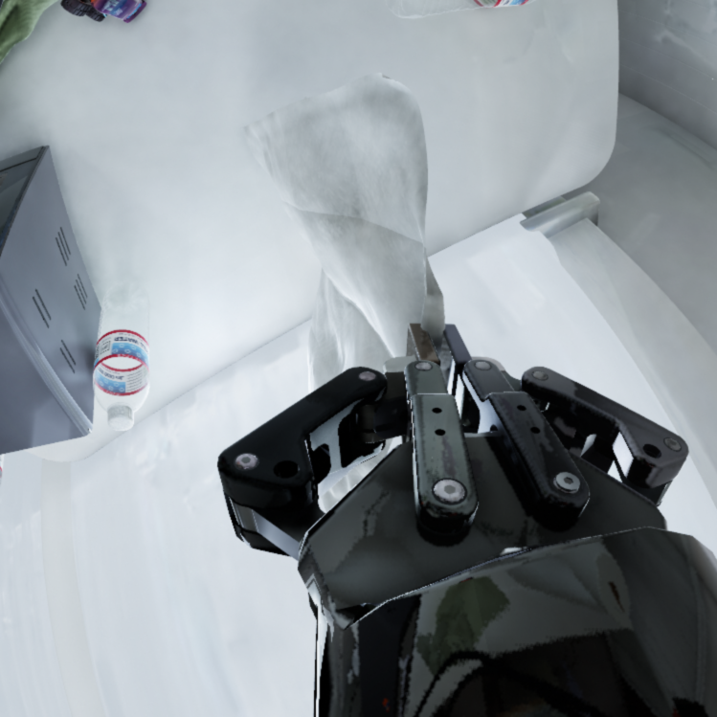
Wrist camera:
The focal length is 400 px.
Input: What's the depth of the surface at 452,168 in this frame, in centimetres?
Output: 48.0 cm from the camera.
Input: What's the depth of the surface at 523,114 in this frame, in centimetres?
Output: 43.7 cm from the camera.
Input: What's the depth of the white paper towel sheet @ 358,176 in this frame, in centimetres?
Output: 19.4 cm from the camera.
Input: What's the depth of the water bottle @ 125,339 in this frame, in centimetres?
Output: 37.2 cm from the camera.
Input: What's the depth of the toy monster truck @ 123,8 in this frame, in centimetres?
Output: 18.8 cm from the camera.
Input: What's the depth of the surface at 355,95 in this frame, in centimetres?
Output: 15.1 cm from the camera.
